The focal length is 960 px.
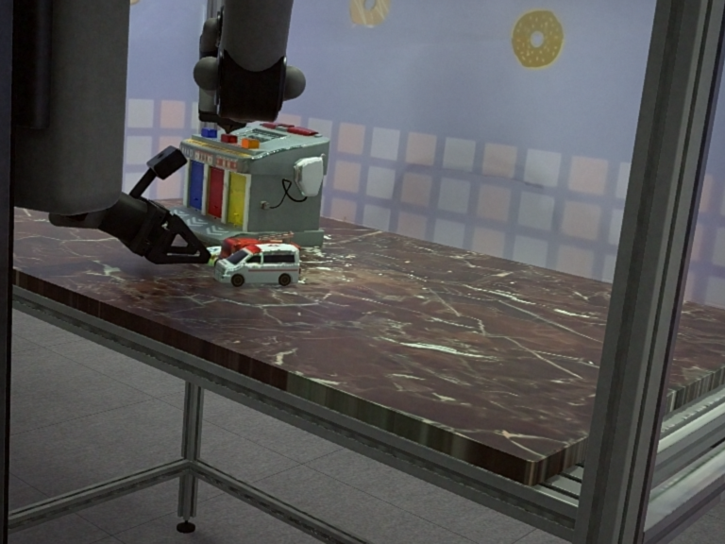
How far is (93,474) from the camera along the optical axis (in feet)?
7.66

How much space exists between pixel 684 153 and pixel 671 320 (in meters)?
0.12

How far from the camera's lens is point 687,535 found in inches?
91.61

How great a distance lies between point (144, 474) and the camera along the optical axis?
197.2 cm

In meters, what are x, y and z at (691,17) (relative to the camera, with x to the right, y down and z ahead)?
(0.208, -0.161, 0.611)

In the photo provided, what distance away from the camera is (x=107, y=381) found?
117.40 inches

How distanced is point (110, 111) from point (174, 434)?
185.2cm

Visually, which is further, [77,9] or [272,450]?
[272,450]

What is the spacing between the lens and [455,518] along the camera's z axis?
229.3cm

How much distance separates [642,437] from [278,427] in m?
2.13

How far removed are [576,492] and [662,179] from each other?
0.829ft

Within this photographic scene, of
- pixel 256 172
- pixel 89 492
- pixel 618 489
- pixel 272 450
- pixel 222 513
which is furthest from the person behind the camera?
pixel 272 450

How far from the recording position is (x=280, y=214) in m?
1.46

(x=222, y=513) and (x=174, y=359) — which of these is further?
(x=222, y=513)

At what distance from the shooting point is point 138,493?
88.93 inches

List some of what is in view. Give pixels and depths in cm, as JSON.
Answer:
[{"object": "white ambulance", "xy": [284, 269], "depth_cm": 120.6}, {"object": "white hexagonal toy attachment", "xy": [307, 182], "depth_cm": 142.8}]

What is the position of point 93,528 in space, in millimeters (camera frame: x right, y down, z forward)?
(-582, 556, 2077)

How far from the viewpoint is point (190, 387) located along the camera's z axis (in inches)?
80.45
